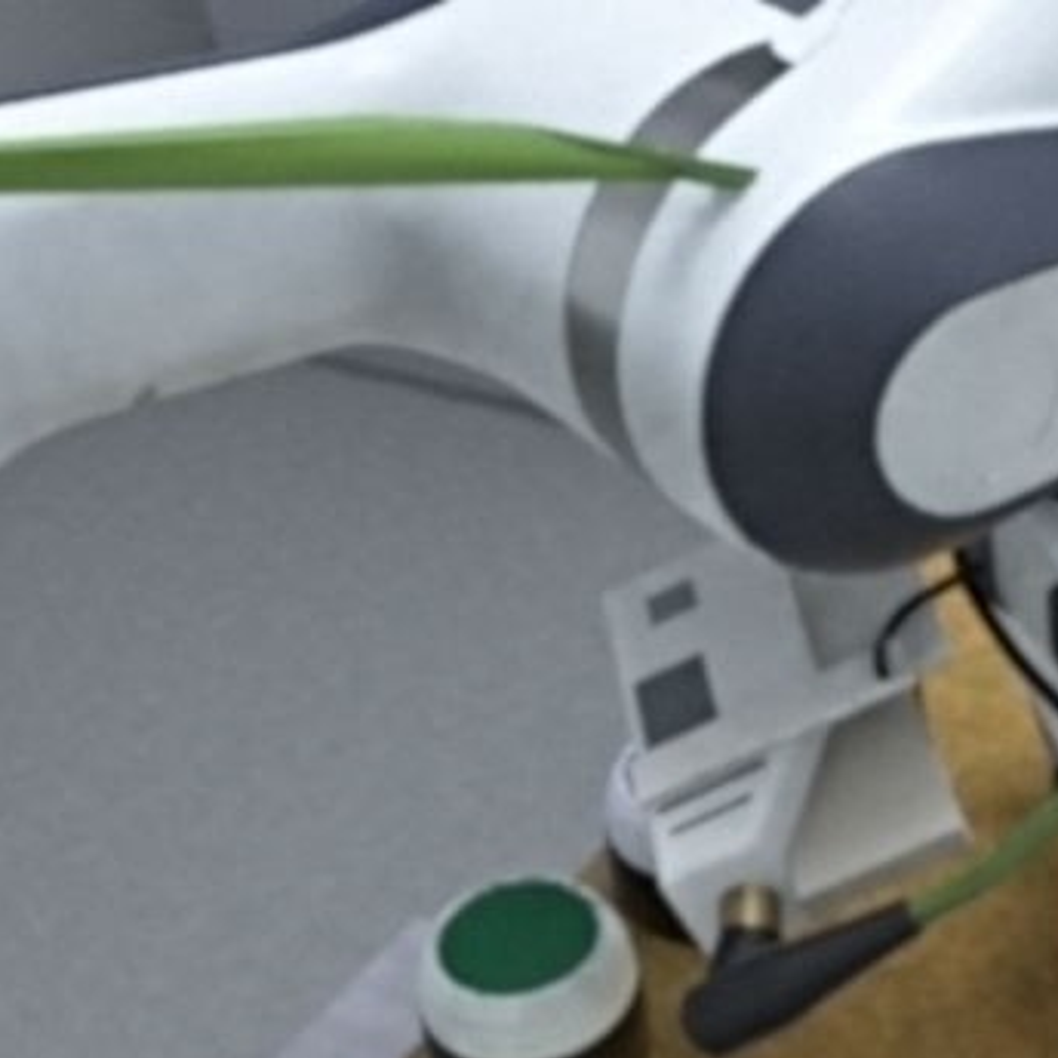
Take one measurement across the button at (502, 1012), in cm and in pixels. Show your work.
Physical size ≈ 6.3 cm
Opposite edges: (421, 1033), (645, 977)
Size in pixels = √((645 - 421)² + (1033 - 977)²) = 231 px
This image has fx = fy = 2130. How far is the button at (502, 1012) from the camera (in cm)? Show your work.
Depth = focal length × physical size / size in pixels = 2130 × 6.3 / 231 = 58.1 cm
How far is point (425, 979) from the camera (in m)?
0.578
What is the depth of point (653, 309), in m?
0.383
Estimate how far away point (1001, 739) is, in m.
0.701
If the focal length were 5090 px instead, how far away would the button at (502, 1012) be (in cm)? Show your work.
Depth = focal length × physical size / size in pixels = 5090 × 6.3 / 231 = 138.8 cm
